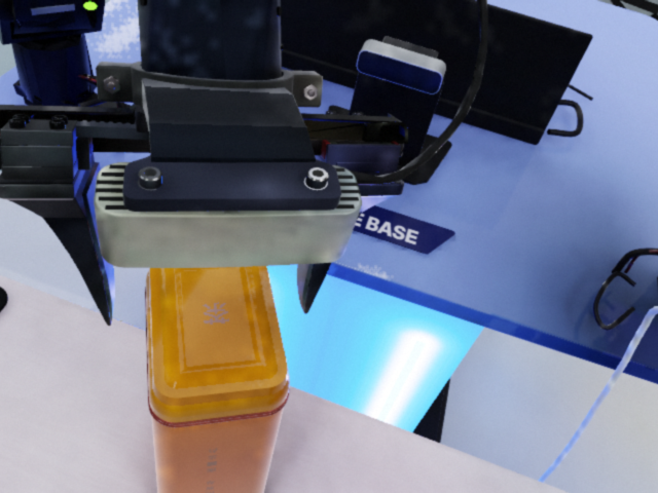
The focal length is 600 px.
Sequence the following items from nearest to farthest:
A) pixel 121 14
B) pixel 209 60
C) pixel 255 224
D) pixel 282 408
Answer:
1. pixel 255 224
2. pixel 209 60
3. pixel 282 408
4. pixel 121 14

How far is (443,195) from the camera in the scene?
1.899 ft

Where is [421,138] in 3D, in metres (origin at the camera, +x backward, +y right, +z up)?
(-0.563, 0.087, 0.102)

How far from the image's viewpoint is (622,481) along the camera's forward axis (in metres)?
1.235

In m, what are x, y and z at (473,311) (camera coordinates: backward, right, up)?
(-0.485, 0.117, -0.053)

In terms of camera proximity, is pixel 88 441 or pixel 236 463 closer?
pixel 236 463

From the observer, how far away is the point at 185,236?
0.166m

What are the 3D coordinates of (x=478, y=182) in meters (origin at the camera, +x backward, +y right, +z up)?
(-0.604, 0.151, 0.065)

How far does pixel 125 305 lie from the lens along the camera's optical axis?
1328 mm

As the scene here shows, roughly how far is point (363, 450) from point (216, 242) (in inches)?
9.96

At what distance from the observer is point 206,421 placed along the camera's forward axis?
255mm

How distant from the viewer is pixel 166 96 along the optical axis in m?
0.194

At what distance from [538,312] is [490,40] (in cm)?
28.5

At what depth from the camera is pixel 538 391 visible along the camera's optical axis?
1355 millimetres

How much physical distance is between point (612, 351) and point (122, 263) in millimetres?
426

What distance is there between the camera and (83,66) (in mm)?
539

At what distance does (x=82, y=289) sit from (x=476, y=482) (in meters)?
1.157

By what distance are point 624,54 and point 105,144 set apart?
2.863 ft

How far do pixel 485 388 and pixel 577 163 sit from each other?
79.6 centimetres

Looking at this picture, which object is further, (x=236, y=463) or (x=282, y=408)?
(x=236, y=463)

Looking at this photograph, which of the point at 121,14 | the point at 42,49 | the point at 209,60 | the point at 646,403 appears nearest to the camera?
the point at 209,60

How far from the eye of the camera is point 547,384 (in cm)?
137.4

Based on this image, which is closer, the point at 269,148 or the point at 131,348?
the point at 269,148
